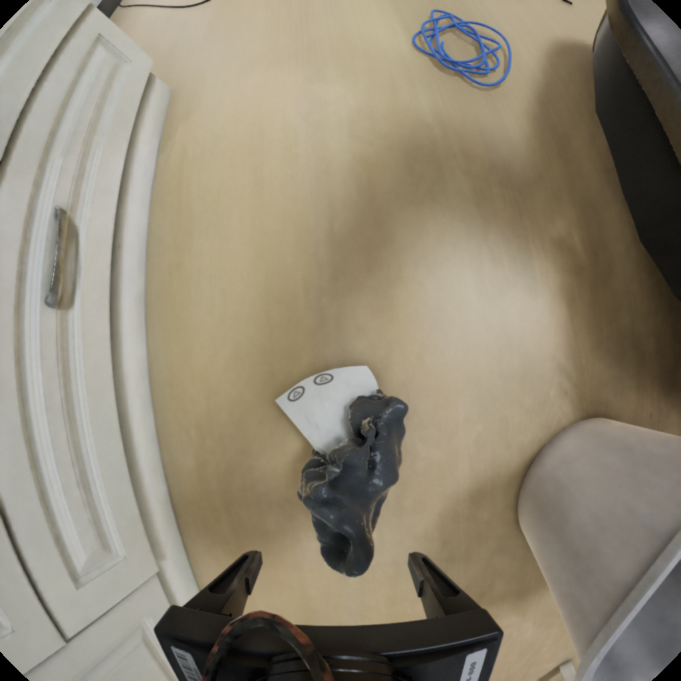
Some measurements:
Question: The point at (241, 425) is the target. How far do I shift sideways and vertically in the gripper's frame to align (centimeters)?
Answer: left: 11.9 cm; up: 4.5 cm

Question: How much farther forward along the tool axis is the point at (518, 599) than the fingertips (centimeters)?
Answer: 17.0 cm

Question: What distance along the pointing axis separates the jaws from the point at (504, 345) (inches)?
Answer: 6.0 in

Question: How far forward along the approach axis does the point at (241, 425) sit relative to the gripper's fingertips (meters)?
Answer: 0.215 m

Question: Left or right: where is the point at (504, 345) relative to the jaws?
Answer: right

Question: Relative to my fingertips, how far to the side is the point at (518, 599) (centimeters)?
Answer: right: 25.4 cm

